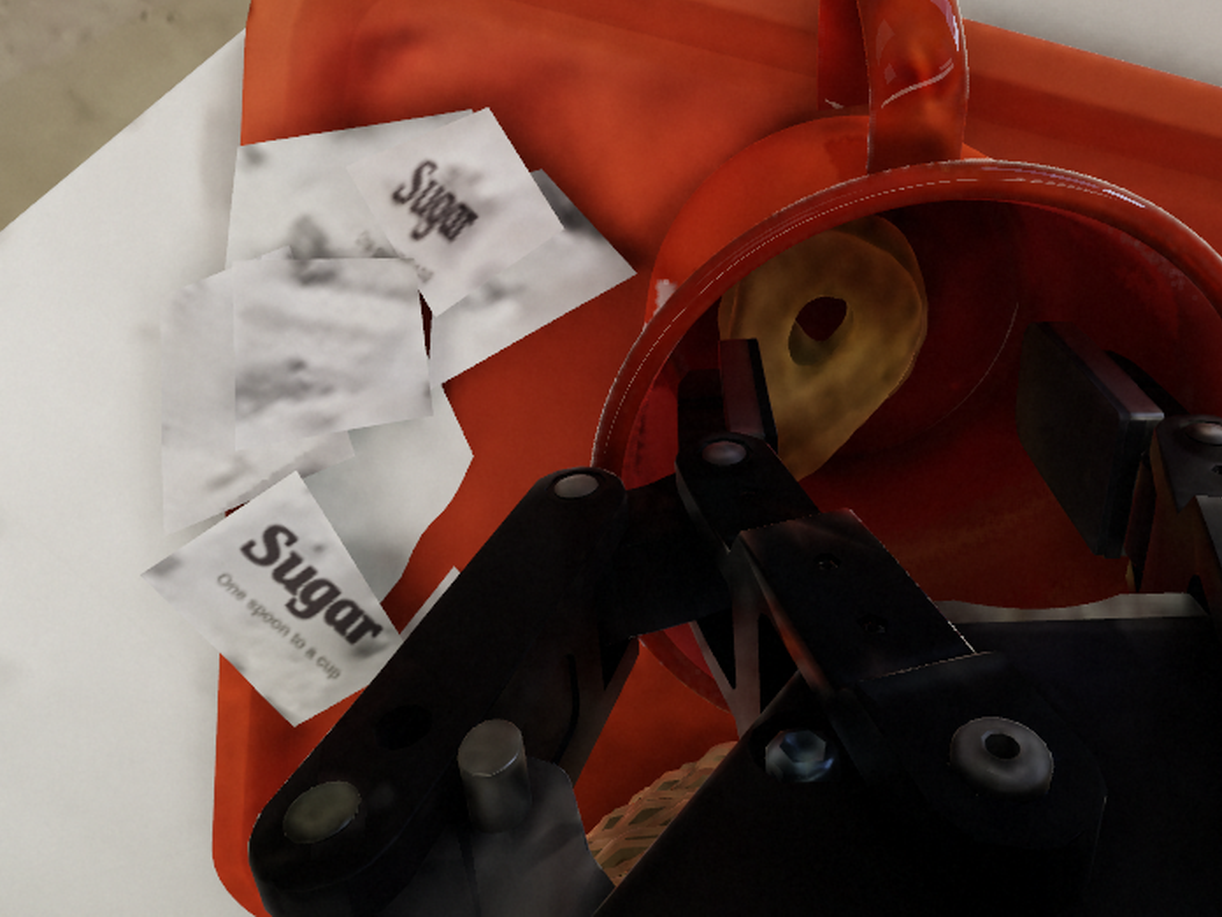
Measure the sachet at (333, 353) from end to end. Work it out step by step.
Physical size ≈ 3.6 cm
Opposite edges: (235, 355), (426, 352)
Apparent size = √((426 - 235)² + (355 - 352)²) = 191 px
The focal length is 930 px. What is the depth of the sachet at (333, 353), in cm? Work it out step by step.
Depth = focal length × physical size / apparent size = 930 × 3.6 / 191 = 17.5 cm
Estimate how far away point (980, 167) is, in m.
0.105
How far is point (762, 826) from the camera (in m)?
0.067
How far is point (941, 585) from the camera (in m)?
0.169
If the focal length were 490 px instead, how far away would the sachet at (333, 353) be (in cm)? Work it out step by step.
Depth = focal length × physical size / apparent size = 490 × 3.6 / 191 = 9.2 cm
